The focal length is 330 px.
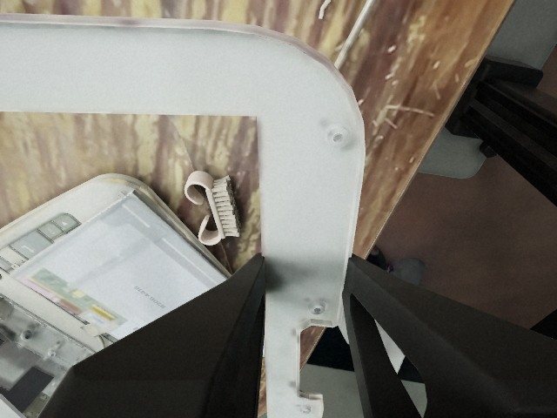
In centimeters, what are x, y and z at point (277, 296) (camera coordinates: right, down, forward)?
(0.0, 3.1, 11.7)

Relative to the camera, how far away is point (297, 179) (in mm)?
89

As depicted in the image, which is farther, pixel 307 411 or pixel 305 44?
pixel 307 411

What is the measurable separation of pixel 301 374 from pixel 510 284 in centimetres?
100.2

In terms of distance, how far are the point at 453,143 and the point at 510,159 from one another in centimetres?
30.0

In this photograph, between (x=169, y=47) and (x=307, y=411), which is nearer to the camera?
(x=169, y=47)

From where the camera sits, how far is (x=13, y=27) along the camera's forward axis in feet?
0.220

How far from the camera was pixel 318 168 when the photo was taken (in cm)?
8.7

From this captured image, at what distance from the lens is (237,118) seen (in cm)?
22.9

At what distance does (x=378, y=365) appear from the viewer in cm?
9.1

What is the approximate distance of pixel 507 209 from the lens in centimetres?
121.9

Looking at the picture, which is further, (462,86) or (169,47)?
(462,86)

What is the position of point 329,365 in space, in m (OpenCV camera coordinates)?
(0.201, 0.617, 1.319)

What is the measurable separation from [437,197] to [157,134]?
1.148 m

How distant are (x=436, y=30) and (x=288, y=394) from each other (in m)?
0.217

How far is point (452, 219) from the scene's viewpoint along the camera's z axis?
4.090ft

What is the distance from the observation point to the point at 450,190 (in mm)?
1166
